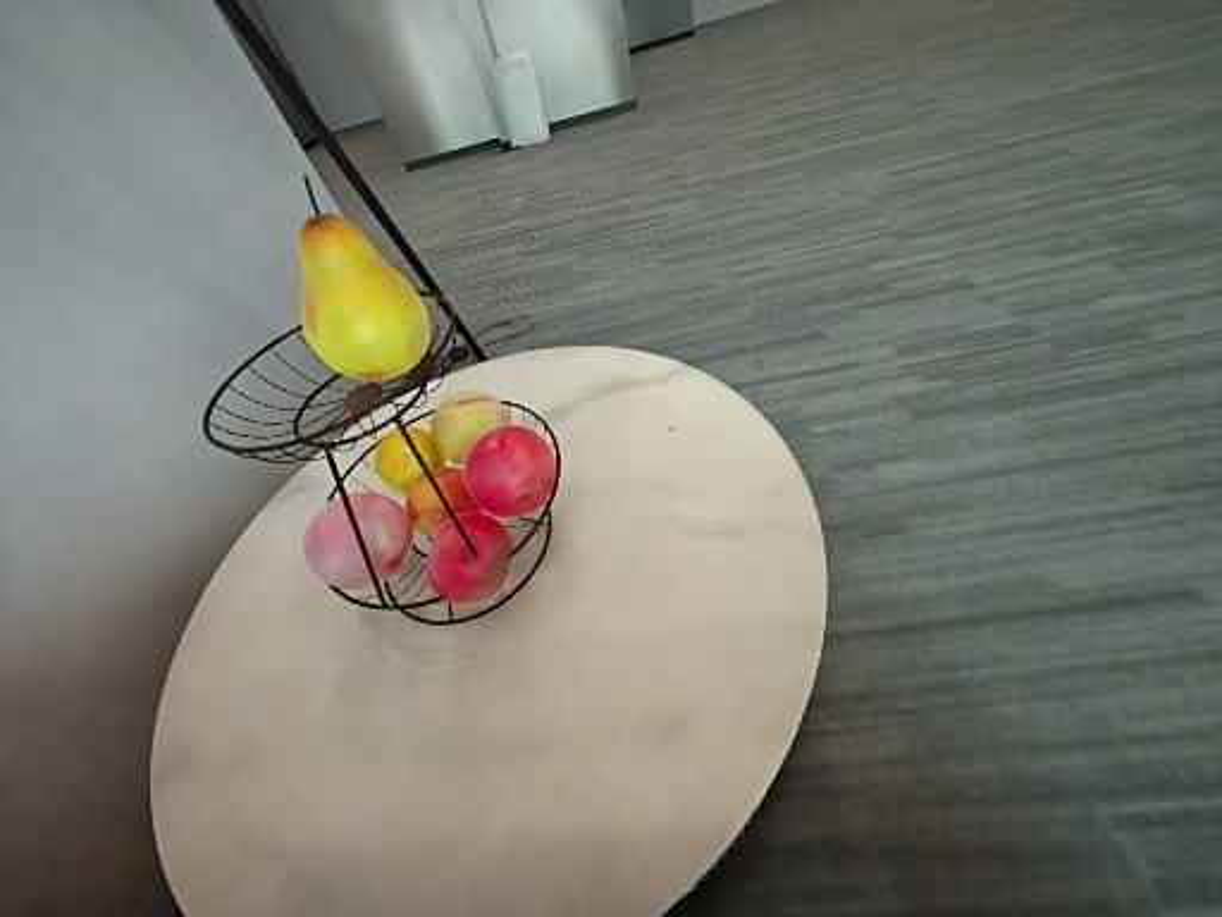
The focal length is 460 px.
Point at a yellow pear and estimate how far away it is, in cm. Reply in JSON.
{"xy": [361, 299], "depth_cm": 25.2}
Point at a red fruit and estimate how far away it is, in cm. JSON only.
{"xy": [449, 579], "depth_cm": 33.8}
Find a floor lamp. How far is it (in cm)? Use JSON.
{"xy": [247, 34], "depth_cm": 53.0}
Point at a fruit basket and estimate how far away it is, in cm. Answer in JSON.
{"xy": [363, 392], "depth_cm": 30.5}
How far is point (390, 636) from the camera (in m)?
0.432
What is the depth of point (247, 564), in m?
0.536
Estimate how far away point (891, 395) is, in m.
0.874
